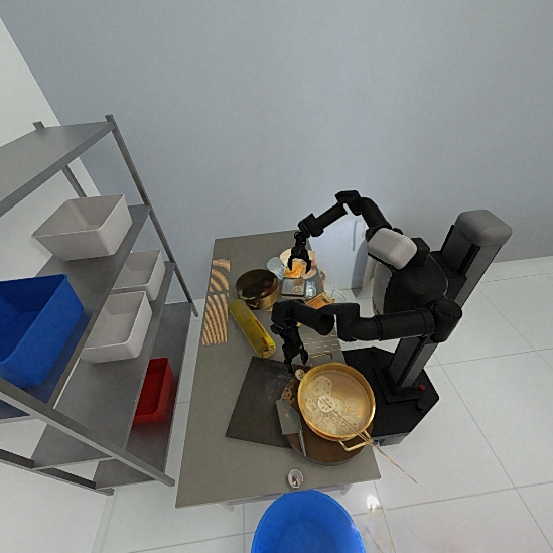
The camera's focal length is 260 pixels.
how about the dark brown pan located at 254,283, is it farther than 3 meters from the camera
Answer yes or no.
No.
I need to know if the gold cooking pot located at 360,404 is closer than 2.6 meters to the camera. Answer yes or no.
Yes.
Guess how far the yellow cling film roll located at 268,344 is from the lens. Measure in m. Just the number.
1.36
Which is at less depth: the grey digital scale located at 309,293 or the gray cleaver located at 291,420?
gray cleaver
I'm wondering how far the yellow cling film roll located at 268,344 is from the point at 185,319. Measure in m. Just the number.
1.25
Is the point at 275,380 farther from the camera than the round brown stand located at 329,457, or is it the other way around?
point at 275,380
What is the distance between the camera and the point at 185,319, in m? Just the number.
2.35
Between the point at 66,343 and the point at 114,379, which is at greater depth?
point at 114,379
